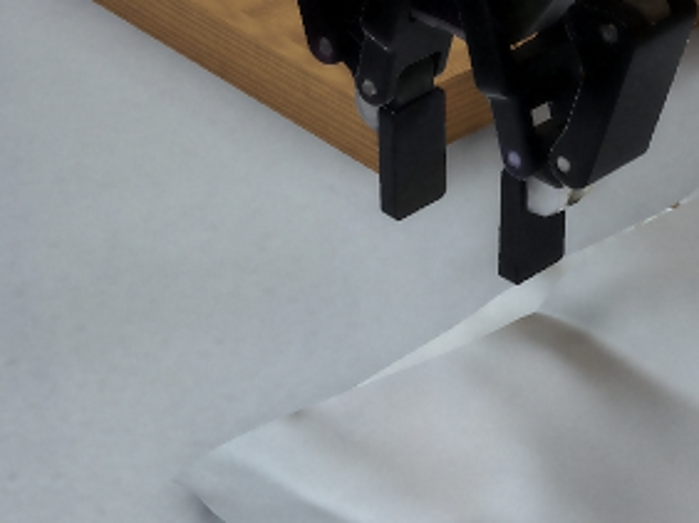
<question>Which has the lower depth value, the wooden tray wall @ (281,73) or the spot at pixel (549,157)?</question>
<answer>the spot at pixel (549,157)</answer>
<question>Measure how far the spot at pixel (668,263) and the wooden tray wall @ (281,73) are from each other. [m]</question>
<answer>~0.165m</answer>
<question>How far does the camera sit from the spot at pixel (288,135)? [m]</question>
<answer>~0.866m</answer>
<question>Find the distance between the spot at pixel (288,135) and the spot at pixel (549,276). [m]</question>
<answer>~0.128m</answer>
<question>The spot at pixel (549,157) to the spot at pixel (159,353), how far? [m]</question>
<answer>~0.144m</answer>
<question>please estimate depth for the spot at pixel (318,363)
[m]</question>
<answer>~0.756m</answer>
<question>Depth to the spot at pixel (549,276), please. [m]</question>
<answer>~0.780m</answer>
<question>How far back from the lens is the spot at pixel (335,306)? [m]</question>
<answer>~0.781m</answer>
